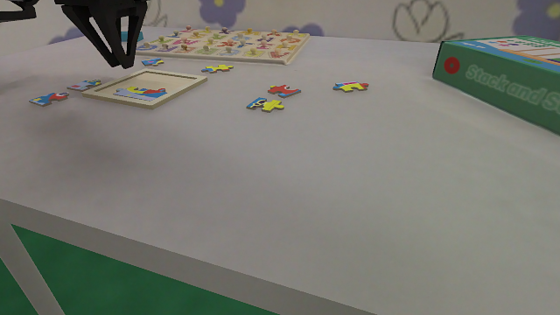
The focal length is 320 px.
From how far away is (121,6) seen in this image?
0.350m

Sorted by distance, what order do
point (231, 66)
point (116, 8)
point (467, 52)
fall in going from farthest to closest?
point (231, 66), point (467, 52), point (116, 8)

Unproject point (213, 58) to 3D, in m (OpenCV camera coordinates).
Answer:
(-0.107, -0.158, 0.514)

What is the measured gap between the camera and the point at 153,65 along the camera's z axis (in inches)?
19.23

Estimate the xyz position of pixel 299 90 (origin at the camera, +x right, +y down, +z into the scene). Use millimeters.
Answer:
(23, -80, 385)

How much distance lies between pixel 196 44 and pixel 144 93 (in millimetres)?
249

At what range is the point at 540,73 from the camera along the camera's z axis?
0.297 metres

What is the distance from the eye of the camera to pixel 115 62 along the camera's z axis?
0.405 m

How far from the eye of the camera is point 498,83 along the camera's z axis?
0.338 metres

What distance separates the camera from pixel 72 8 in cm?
34.6

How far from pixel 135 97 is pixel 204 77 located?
0.313 feet

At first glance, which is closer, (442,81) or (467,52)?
(467,52)

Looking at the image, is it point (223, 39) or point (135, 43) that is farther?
point (223, 39)

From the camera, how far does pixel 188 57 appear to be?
1.719 ft

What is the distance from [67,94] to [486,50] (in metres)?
0.486

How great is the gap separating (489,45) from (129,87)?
44.1 centimetres

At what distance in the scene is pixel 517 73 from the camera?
317mm
